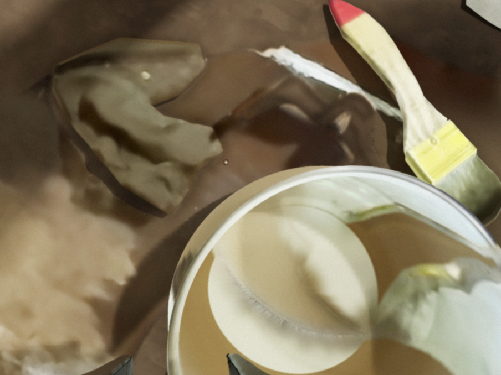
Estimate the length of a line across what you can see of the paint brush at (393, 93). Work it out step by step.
Real size ≈ 19.3 cm
Endpoints: (330, 11), (492, 221)
Size in pixels = √((492 − 330)² + (221 − 11)²) = 265 px
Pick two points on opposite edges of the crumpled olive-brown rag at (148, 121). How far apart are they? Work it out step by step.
Real size ≈ 12.5 cm
Endpoints: (113, 39), (182, 200)
Size in pixels = √((182 − 113)² + (200 − 39)²) = 175 px
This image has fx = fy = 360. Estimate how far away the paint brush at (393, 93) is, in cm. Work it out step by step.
Depth = focal length × real size / size in pixels = 360 × 19.3 / 265 = 26.2 cm
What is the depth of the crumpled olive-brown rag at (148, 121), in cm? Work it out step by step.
Depth = focal length × real size / size in pixels = 360 × 12.5 / 175 = 25.7 cm
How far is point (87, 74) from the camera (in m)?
0.249
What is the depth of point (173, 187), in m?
0.245
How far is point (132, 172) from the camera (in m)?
0.242
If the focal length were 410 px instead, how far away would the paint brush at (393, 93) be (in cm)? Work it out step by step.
Depth = focal length × real size / size in pixels = 410 × 19.3 / 265 = 29.9 cm
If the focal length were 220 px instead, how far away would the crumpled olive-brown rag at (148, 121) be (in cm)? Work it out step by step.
Depth = focal length × real size / size in pixels = 220 × 12.5 / 175 = 15.7 cm
